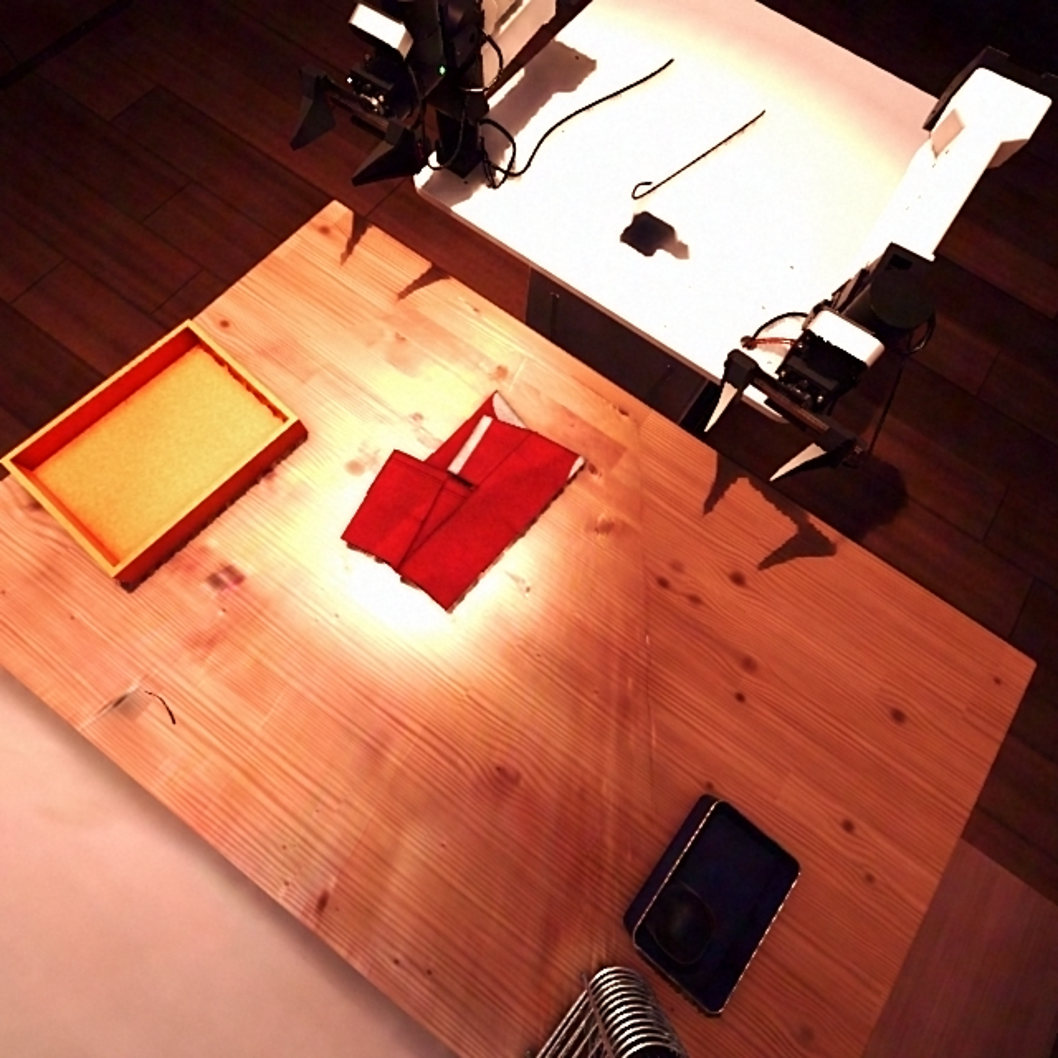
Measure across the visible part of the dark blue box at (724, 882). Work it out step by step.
True size ≈ 17.6 cm
Endpoints: (666, 973), (760, 828)
Apparent size = √((760 − 666)² + (973 − 828)²) = 173 px
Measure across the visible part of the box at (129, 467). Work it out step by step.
True size ≈ 27.6 cm
Endpoints: (63, 525), (243, 368)
Apparent size = √((243 − 63)² + (525 − 368)²) = 239 px
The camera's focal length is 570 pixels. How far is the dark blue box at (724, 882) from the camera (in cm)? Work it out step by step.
Depth = focal length × true size ÷ apparent size = 570 × 17.6 ÷ 173 = 58.0 cm
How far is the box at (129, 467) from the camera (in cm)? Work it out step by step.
Depth = focal length × true size ÷ apparent size = 570 × 27.6 ÷ 239 = 65.8 cm
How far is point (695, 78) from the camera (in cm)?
96.2
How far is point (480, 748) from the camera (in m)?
0.655
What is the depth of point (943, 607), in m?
0.741
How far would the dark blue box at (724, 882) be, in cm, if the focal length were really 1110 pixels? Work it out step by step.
Depth = focal length × true size ÷ apparent size = 1110 × 17.6 ÷ 173 = 112.9 cm
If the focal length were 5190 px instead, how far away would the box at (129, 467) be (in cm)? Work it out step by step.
Depth = focal length × true size ÷ apparent size = 5190 × 27.6 ÷ 239 = 599.3 cm
